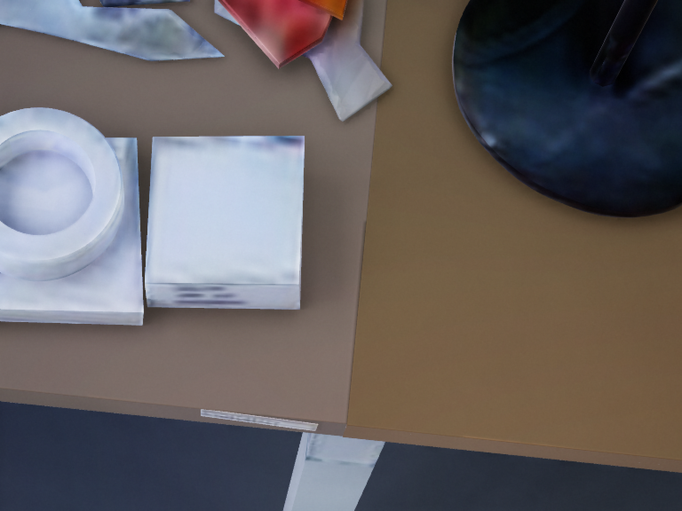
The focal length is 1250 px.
When you look at this picture and think about how far things are from the camera, which would you say is nearer, the spot at pixel (488, 480) or the small box @ (231, 245)?
Options: the spot at pixel (488, 480) | the small box @ (231, 245)
the small box @ (231, 245)
Taking depth into account, what's the distance between the flat bag @ (65, 20) and the small box @ (231, 245)?
Options: 8 inches | 3 inches | 5 inches | 13 inches
8 inches
From this vantage point, how far off is the flat bag @ (65, 20)?
Options: 51 inches | 32 inches
32 inches
Which sits further from the lens, the spot at pixel (160, 205) or the spot at pixel (579, 489)?
Options: the spot at pixel (160, 205) | the spot at pixel (579, 489)
the spot at pixel (579, 489)
Range to the spot at pixel (248, 144)?
Options: 19 inches | 30 inches
30 inches
What's the length of the vector from the spot at pixel (488, 480) to the spot at pixel (579, 489)?
Options: 4 inches | 2 inches
4 inches
